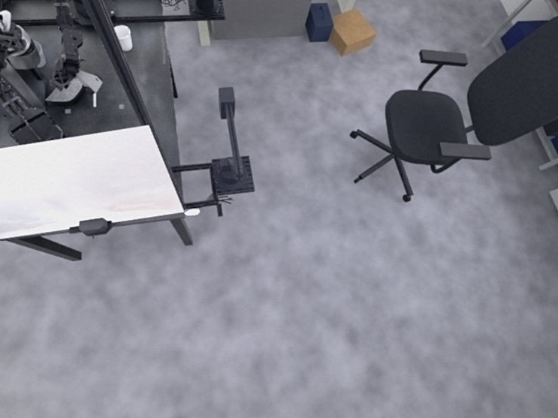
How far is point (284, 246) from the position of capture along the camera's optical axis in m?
1.985

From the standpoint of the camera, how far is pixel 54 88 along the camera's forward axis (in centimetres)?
125.7

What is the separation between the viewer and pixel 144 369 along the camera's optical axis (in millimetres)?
1632

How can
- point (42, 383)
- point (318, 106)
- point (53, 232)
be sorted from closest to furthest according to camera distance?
point (53, 232), point (42, 383), point (318, 106)

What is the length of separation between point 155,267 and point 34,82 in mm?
1107

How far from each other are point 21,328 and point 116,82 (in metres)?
1.434

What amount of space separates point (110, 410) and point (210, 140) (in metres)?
1.698

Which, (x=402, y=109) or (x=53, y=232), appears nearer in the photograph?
(x=53, y=232)

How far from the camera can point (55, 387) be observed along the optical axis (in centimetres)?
152.9

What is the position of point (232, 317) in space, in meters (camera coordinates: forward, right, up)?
(1.797, -0.280, -0.646)

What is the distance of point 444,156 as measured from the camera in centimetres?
156.3

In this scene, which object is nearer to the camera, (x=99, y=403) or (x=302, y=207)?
(x=99, y=403)

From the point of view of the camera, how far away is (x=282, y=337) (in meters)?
1.815

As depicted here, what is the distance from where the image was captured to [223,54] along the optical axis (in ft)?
7.783

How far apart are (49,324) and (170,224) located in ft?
2.806

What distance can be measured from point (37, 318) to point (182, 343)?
2.688ft

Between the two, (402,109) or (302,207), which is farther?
(302,207)

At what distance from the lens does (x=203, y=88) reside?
2245mm

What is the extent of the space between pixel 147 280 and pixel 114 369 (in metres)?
0.494

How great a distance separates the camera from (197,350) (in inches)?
67.34

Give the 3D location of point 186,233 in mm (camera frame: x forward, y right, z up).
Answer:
(1575, -490, -127)

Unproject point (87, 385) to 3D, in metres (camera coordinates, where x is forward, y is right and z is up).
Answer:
(1.560, -1.027, -0.946)

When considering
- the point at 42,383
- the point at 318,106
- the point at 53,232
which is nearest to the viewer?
the point at 53,232
